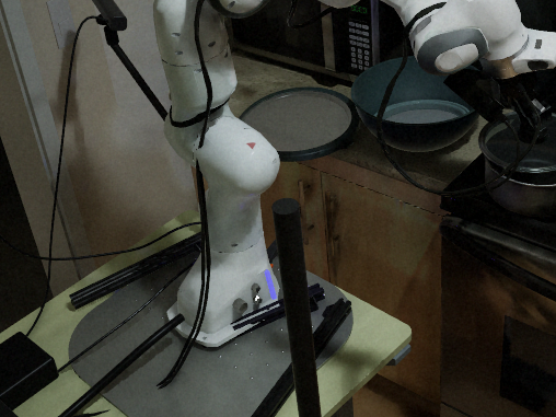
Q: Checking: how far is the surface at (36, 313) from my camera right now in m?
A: 1.74m
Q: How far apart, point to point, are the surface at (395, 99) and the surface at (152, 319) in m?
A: 0.80m
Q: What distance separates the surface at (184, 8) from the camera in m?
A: 1.30m
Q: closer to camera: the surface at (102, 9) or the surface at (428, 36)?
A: the surface at (428, 36)
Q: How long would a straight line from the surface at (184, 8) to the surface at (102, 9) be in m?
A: 0.50m
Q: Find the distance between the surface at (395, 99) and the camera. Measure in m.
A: 2.09m
